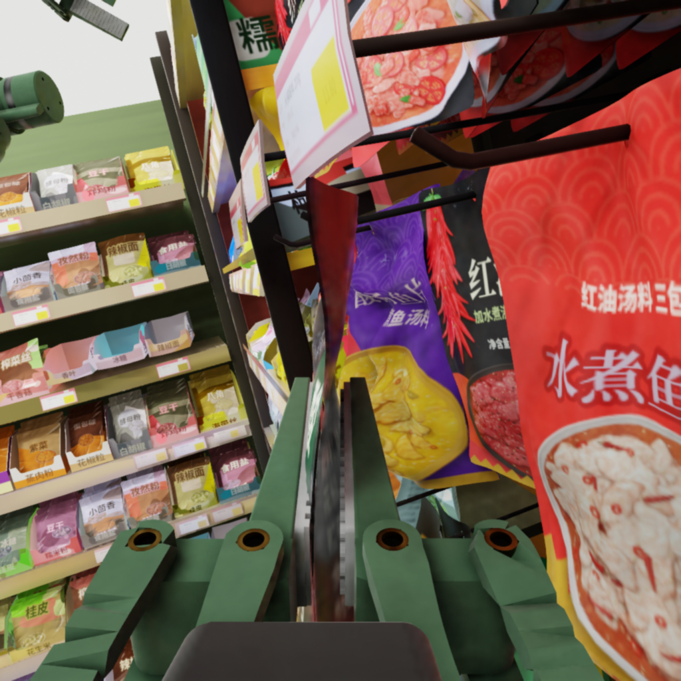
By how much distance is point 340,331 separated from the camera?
0.416ft

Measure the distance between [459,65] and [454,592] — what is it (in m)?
0.340

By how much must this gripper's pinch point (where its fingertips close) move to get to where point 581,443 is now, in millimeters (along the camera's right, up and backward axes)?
(110, -22, -76)

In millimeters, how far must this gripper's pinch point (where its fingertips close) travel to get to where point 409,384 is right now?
335

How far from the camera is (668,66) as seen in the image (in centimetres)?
42.8

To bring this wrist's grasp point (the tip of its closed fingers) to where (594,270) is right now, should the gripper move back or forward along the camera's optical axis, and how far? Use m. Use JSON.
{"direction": "forward", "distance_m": 0.054}

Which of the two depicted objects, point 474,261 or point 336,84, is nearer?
point 336,84

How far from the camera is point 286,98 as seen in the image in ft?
0.693

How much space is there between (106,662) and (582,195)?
226mm

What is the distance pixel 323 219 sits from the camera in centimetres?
12.3

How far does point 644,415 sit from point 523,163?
0.123 m

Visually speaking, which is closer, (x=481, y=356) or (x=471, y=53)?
(x=471, y=53)

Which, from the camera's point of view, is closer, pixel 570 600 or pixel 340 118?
pixel 340 118

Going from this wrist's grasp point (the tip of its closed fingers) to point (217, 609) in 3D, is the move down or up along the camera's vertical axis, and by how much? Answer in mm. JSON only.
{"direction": "down", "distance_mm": 19}

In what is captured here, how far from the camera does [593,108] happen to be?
51.0cm

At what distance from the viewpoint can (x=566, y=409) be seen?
0.862 ft

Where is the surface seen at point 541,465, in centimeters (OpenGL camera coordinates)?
(10.4, -6.5, -30.1)

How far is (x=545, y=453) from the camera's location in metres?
0.289

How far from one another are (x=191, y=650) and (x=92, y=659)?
46 mm

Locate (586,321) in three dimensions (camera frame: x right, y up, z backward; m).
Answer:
(0.104, 0.008, -0.246)

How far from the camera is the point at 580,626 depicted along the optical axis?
0.886ft

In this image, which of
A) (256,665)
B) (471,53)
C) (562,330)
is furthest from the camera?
(471,53)

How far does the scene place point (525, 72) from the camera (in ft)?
1.366

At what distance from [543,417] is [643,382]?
0.240 feet

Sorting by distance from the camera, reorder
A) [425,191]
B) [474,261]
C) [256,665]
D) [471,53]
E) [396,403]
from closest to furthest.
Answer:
[256,665] < [471,53] < [474,261] < [425,191] < [396,403]

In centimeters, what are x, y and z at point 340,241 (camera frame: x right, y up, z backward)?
(0.0, 2.3, -13.4)

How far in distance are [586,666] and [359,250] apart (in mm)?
503
